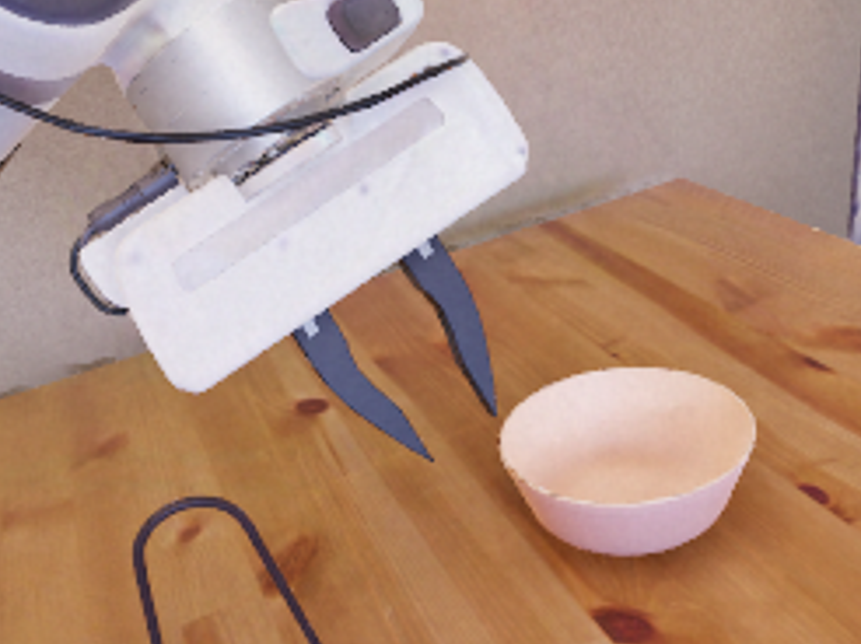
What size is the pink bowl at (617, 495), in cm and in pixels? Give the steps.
True span ≈ 12.1 cm
Edges: (504, 462), (744, 462)
Span in pixels = 744 - 504 = 240 px
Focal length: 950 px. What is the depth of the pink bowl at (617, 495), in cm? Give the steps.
Depth = focal length × true span / span in pixels = 950 × 12.1 / 240 = 47.9 cm
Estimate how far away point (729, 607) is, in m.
0.444
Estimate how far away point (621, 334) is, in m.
0.679
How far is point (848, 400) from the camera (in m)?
0.560
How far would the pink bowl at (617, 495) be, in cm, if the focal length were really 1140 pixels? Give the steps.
Depth = focal length × true span / span in pixels = 1140 × 12.1 / 240 = 57.5 cm
